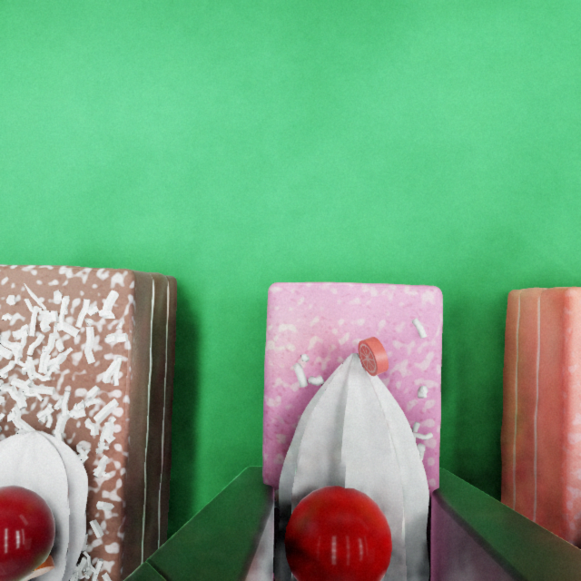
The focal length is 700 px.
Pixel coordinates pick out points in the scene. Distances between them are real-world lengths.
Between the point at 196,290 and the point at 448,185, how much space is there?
0.173ft

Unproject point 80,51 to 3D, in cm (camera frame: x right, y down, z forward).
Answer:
(-4.1, -4.7, 13.7)

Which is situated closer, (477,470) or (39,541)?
(39,541)

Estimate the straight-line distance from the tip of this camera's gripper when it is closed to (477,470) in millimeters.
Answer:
38

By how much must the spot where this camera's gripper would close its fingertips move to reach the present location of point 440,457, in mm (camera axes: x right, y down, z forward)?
(22, 0, 26)

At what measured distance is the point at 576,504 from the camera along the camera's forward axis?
10.0 cm

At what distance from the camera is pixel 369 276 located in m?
0.134

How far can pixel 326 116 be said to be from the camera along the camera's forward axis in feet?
0.440

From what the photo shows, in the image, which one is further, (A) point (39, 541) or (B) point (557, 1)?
(B) point (557, 1)

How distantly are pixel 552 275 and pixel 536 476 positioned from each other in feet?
0.126

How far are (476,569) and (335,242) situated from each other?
0.231 ft

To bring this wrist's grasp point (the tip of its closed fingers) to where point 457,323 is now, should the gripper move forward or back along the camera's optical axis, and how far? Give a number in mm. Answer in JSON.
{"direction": "forward", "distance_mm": 26}

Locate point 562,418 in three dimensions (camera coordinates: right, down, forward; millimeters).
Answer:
(40, 19, 102)

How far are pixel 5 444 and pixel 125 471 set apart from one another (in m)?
0.017

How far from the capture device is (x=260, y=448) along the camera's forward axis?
0.135m

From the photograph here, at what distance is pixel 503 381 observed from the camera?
13.2cm

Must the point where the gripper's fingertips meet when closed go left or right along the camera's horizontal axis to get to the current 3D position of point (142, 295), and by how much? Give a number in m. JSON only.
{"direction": "left", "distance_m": 0.030}

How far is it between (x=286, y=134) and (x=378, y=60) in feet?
0.074

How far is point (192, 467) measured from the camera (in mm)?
135

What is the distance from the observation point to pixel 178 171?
5.28 inches

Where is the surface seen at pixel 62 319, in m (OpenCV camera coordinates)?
(-0.034, 0.004, 0.103)

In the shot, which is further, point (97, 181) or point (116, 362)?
point (97, 181)

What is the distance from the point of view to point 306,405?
9.4cm

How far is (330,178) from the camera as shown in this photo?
0.134 metres

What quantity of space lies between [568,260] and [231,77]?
0.073 meters
